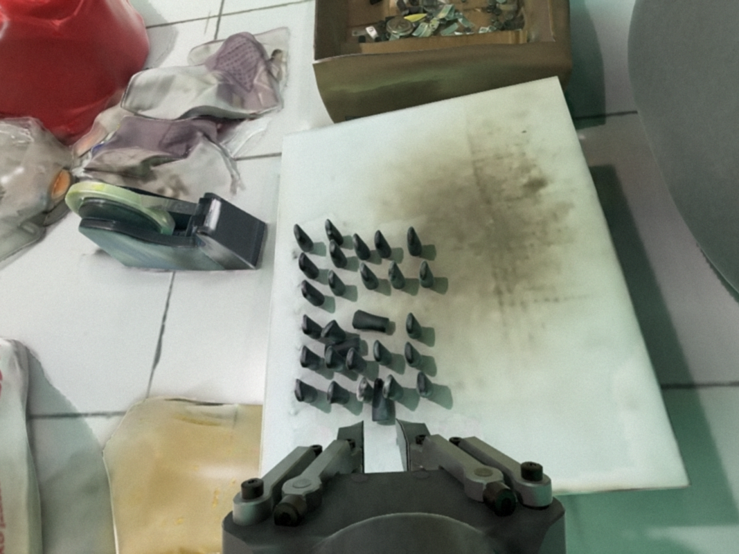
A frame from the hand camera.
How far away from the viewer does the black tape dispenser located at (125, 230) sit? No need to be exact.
41 centimeters
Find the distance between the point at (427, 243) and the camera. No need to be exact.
29 centimeters
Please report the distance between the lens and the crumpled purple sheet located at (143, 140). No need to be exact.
54 centimeters
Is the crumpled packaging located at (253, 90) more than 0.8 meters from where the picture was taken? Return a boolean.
false
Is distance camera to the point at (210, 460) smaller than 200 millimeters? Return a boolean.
false
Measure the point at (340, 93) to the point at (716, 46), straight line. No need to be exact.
31 centimeters
